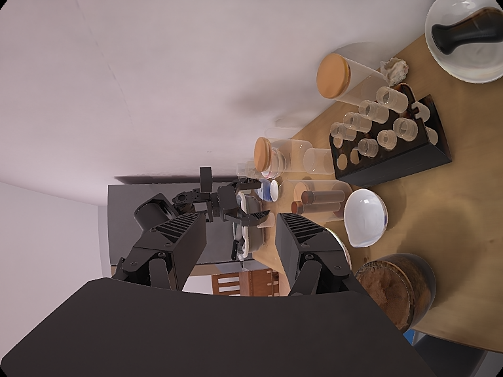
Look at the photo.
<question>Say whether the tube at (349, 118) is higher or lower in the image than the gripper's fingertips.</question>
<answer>Higher</answer>
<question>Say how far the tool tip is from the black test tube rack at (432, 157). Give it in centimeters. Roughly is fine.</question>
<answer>Approximately 28 cm</answer>
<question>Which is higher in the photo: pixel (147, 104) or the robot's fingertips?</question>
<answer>Pixel (147, 104)</answer>
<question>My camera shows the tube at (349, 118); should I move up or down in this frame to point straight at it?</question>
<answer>Up</answer>
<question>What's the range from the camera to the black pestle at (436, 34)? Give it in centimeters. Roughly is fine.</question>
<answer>Approximately 15 cm</answer>
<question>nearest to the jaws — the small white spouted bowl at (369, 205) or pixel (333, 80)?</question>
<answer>Pixel (333, 80)</answer>
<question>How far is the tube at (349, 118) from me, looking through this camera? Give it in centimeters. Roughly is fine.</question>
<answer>Approximately 31 cm</answer>
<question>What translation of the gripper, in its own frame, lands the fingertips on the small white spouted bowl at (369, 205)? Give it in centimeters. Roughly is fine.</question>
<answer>Right by 25 cm, down by 6 cm, forward by 23 cm</answer>
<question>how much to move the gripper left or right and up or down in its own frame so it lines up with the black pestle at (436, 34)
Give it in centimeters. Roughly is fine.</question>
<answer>Right by 25 cm, up by 23 cm</answer>
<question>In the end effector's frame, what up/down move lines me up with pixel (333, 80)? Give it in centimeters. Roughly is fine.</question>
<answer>Up by 17 cm</answer>
